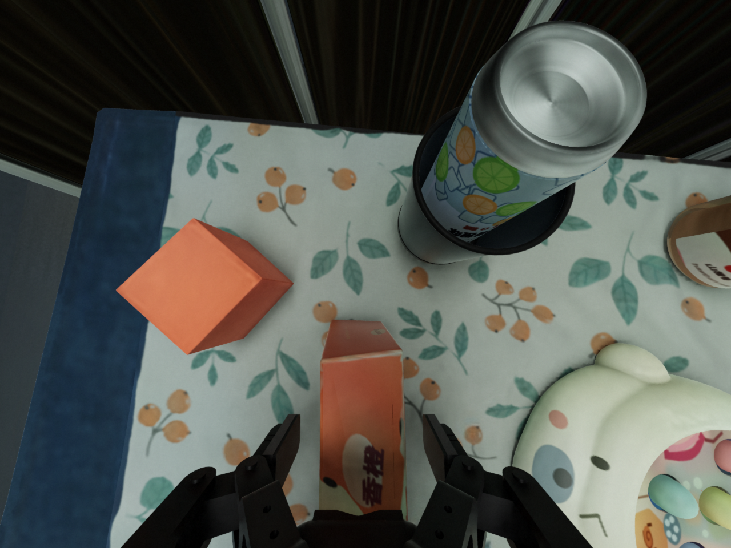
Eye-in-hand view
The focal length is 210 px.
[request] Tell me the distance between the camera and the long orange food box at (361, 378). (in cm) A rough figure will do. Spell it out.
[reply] Twelve centimetres
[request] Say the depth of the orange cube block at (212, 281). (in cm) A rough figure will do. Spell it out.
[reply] Fourteen centimetres
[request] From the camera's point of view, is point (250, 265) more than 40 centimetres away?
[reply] No
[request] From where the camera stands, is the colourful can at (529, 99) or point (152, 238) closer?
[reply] The colourful can at (529, 99)
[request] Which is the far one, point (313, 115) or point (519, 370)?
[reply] Point (313, 115)
